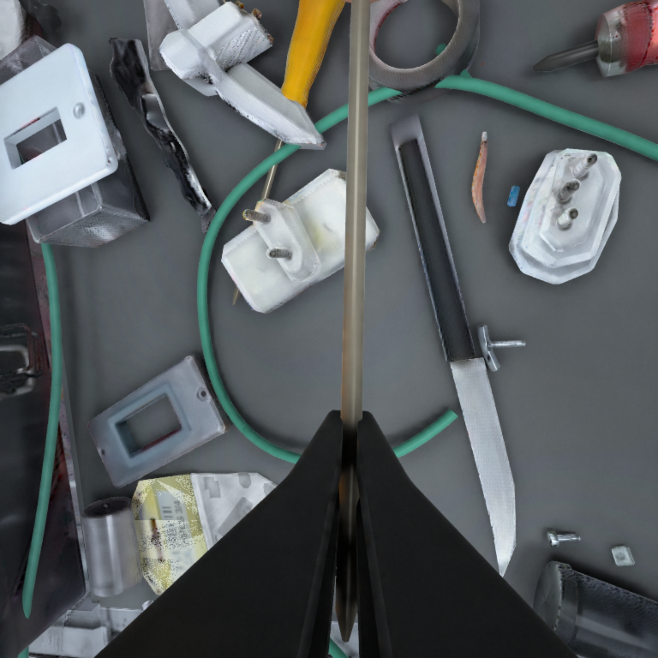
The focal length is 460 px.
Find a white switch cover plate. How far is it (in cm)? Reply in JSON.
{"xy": [31, 190], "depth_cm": 23.3}
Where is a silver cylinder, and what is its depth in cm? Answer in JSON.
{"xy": [112, 572], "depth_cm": 26.6}
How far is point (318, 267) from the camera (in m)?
0.22
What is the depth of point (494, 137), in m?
0.21
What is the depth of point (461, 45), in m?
0.20
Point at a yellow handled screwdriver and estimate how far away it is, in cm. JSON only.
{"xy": [313, 27], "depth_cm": 21.7}
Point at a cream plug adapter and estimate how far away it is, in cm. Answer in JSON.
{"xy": [302, 225], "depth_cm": 22.0}
